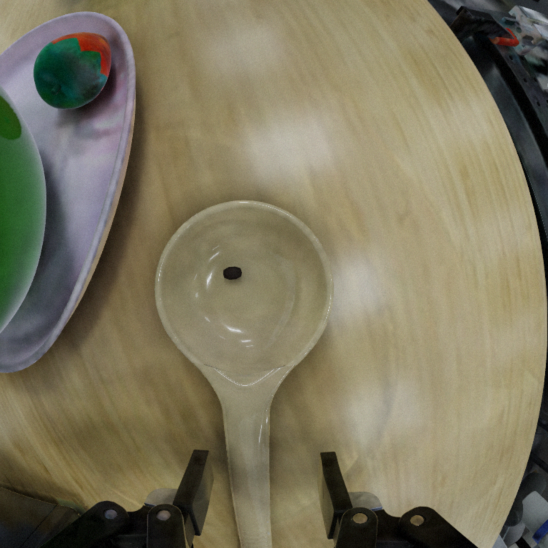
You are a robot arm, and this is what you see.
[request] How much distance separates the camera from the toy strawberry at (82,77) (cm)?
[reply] 8.2 cm.
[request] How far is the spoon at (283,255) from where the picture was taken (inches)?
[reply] 4.3 in.
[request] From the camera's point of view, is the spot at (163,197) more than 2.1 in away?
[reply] Yes.
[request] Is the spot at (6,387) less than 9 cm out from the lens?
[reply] No.
